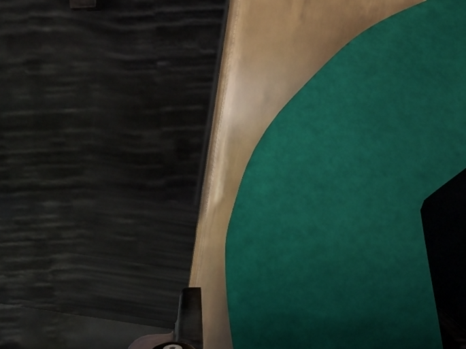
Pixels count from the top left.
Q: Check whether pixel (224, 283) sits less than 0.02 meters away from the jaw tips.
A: No.
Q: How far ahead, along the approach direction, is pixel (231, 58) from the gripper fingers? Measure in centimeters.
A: 2.6 centimeters.
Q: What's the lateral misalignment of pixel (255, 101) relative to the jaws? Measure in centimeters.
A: 1.1 centimeters left.
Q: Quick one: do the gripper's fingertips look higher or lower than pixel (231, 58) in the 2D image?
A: Lower.
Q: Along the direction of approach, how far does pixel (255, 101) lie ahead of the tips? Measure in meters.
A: 0.025 meters.
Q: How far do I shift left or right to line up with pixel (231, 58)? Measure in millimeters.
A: 20 millimeters left.
